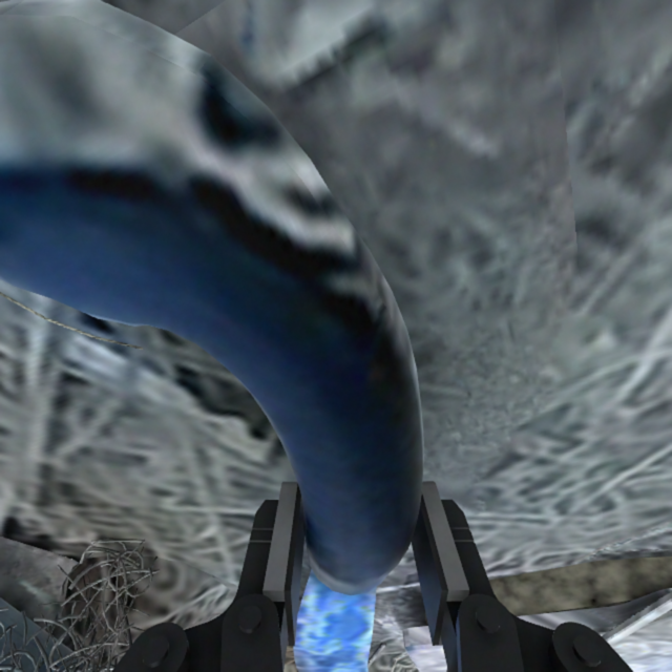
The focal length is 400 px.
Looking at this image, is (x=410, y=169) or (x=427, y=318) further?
(x=427, y=318)

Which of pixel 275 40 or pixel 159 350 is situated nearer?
pixel 275 40

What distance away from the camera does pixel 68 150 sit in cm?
4.5

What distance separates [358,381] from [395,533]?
59 mm

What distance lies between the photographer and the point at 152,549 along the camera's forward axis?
0.661 feet

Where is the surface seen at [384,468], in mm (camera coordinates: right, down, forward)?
(10, 28, 84)

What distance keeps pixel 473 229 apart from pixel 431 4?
4.4cm

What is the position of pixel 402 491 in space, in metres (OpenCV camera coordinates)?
(0.016, 0.037, 0.094)

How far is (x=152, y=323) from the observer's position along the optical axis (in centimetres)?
6.3

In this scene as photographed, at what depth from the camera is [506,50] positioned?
72 mm

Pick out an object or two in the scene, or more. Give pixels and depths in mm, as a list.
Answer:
- curved dark blue handle (174, 149): 46 mm

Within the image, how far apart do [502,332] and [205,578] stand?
210 millimetres

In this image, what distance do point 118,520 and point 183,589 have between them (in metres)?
0.062

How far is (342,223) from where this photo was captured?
61 mm

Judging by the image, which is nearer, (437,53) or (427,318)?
(437,53)

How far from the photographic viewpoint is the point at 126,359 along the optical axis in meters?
0.119

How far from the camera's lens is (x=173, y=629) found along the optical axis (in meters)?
0.085

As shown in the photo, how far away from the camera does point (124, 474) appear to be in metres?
0.158
